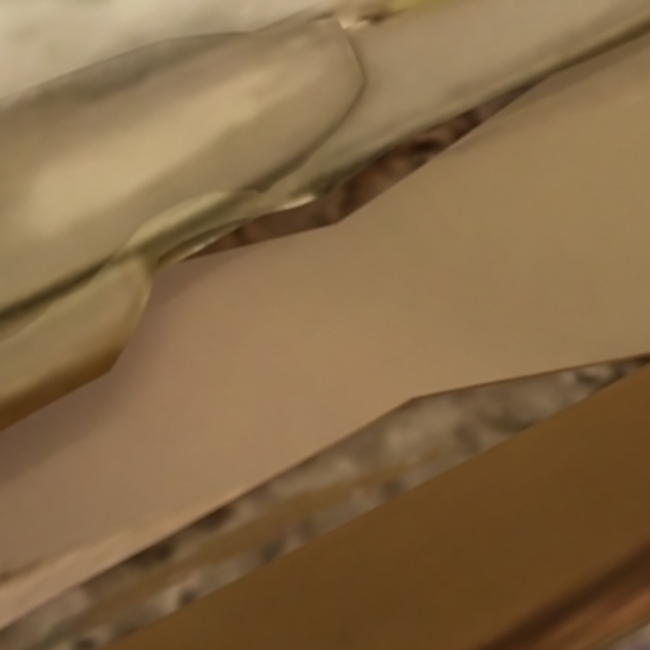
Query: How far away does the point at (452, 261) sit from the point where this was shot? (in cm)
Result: 18.0 cm
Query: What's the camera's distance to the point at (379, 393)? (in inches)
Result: 6.7 in
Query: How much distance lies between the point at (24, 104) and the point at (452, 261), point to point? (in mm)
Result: 78 mm
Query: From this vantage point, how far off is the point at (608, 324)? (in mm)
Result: 172 mm
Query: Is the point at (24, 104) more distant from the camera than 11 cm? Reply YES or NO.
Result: YES
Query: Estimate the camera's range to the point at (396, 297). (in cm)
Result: 17.8 cm
